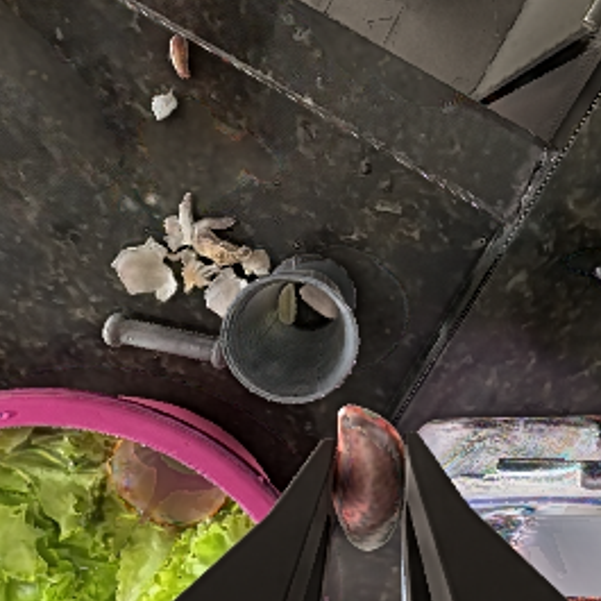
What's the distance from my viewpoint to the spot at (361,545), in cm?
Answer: 10.4 cm
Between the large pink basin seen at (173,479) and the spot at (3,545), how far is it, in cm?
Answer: 10.5 cm
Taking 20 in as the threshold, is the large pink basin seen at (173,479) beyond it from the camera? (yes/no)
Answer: No
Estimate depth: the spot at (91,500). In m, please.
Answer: 0.339 m
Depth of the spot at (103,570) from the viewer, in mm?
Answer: 354 mm
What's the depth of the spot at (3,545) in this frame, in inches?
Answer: 13.2 in
